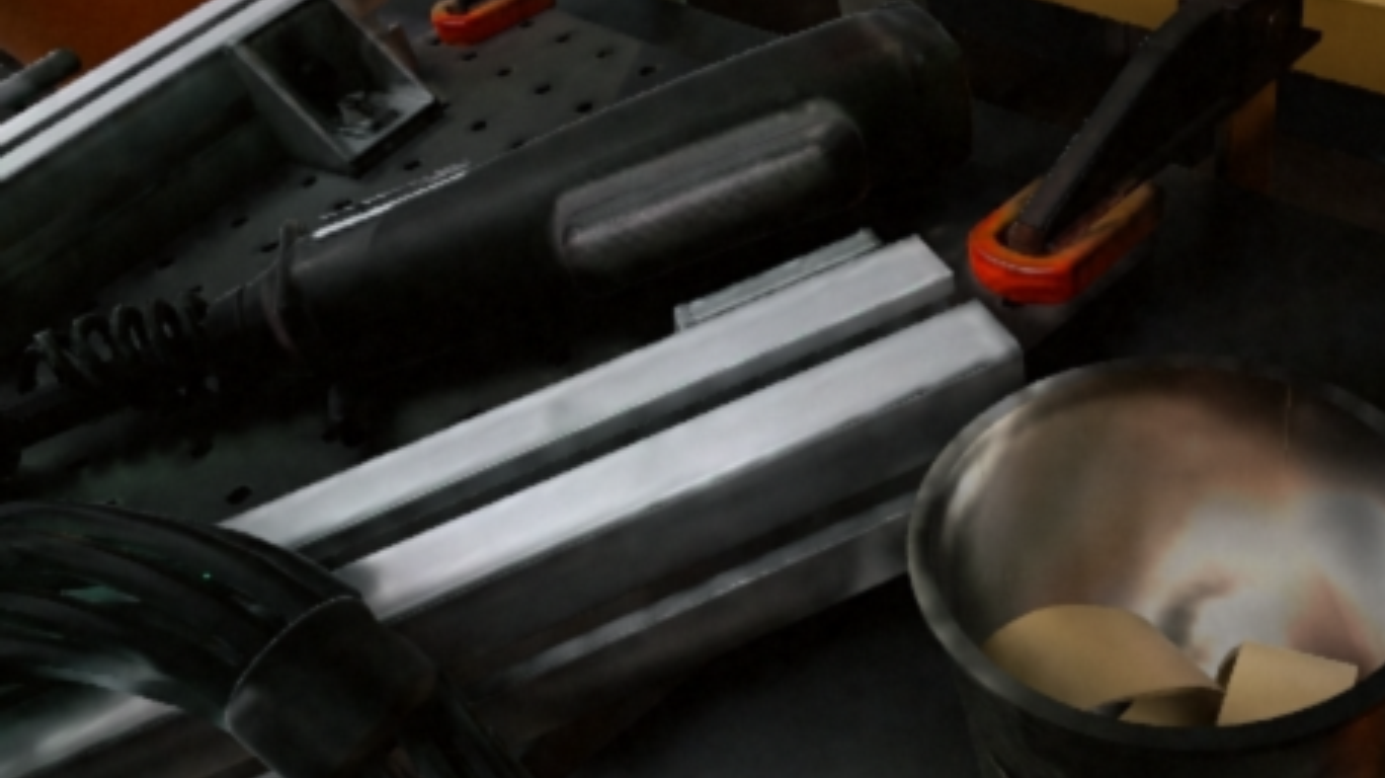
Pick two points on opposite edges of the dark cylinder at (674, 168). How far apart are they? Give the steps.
Physical size: about 18.2 cm
Edges: (235, 373), (951, 39)
Size in the image = sqrt((951 - 235)^2 + (373 - 39)^2) = 790 px
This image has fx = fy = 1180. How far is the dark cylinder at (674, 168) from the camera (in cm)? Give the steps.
Distance = focal length * physical size / size in the image = 1180 * 18.2 / 790 = 27.2 cm
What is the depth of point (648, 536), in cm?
18.3
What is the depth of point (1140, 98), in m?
0.254
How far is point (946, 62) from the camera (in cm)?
26.6
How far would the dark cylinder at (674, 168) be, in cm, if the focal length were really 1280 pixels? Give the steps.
Distance = focal length * physical size / size in the image = 1280 * 18.2 / 790 = 29.5 cm
